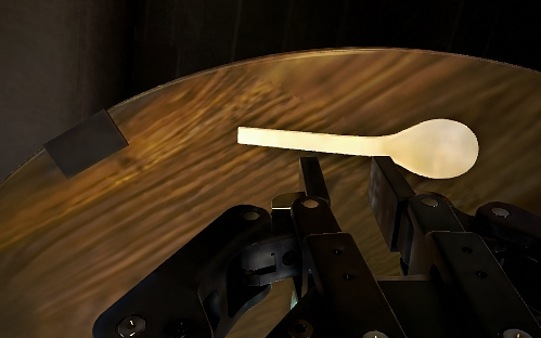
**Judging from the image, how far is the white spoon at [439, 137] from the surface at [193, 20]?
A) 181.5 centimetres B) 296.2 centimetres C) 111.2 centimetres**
C

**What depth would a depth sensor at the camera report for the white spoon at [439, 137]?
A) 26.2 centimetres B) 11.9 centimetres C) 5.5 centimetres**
A

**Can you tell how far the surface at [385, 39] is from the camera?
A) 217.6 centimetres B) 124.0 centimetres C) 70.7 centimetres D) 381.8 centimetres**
B

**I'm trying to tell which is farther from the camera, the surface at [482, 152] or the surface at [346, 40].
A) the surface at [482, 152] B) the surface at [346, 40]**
B

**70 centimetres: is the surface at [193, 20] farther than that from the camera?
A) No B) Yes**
B

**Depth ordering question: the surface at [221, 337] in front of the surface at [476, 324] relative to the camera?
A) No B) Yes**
A

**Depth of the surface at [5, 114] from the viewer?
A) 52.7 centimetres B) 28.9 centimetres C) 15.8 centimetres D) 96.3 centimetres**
D

